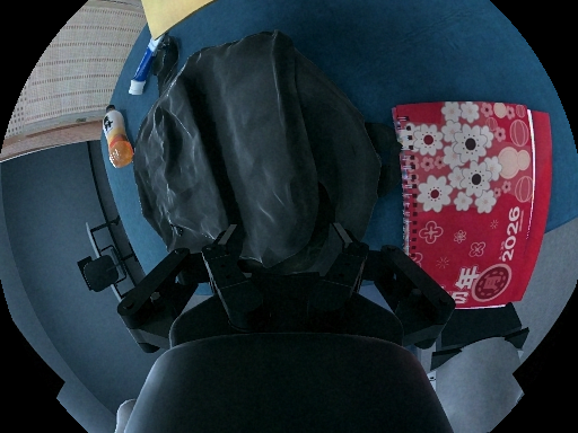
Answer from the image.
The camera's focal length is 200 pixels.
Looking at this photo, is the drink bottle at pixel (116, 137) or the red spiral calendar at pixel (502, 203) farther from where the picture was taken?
the drink bottle

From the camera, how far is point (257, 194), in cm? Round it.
21 cm

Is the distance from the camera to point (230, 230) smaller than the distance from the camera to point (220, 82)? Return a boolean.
true

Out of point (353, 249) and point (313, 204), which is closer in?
point (353, 249)

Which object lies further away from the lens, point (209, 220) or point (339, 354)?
point (209, 220)

